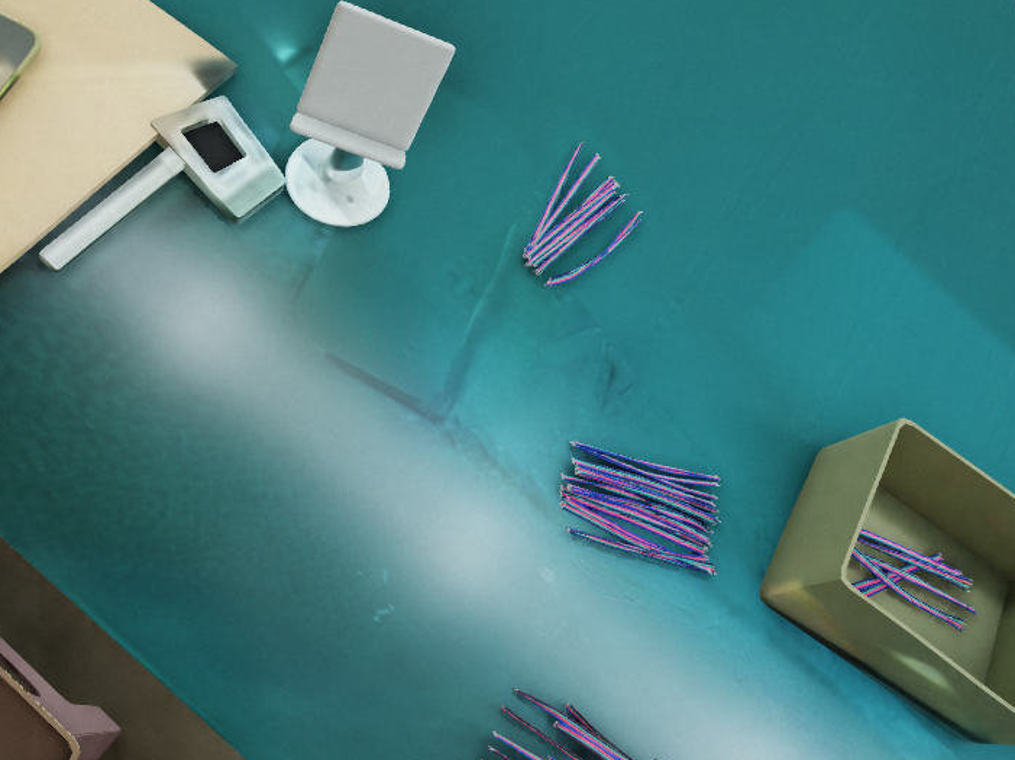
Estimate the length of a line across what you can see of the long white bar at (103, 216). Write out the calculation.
Physical span ~ 10.7 cm
Edges: (46, 264), (178, 156)
Apparent span = sqrt((178 - 46)**2 + (264 - 156)**2) = 171 px
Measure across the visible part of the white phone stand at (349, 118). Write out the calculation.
Physical span ~ 6.9 cm
Edges: (300, 98), (411, 143)
Apparent span = sqrt((411 - 300)**2 + (143 - 98)**2) = 120 px
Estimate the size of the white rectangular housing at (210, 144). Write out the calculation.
Physical span ~ 8.2 cm
Edges: (183, 108), (259, 209)
Apparent span = sqrt((259 - 183)**2 + (209 - 108)**2) = 126 px
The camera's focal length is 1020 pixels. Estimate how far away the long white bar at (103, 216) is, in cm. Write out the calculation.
Depth = focal length * physical span / apparent span = 1020 * 10.7 / 171 = 63.8 cm
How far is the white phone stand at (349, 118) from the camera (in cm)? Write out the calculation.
Depth = focal length * physical span / apparent span = 1020 * 6.9 / 120 = 58.6 cm
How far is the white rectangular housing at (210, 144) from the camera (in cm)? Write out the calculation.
Depth = focal length * physical span / apparent span = 1020 * 8.2 / 126 = 66.4 cm
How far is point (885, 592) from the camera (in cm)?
64.6
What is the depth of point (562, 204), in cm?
70.5
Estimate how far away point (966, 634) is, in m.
0.647
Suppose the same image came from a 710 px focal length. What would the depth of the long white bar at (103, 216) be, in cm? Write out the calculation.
Depth = focal length * physical span / apparent span = 710 * 10.7 / 171 = 44.4 cm
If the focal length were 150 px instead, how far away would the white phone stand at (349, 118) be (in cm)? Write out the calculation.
Depth = focal length * physical span / apparent span = 150 * 6.9 / 120 = 8.6 cm
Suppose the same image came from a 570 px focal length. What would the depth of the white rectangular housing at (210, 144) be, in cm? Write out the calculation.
Depth = focal length * physical span / apparent span = 570 * 8.2 / 126 = 37.1 cm
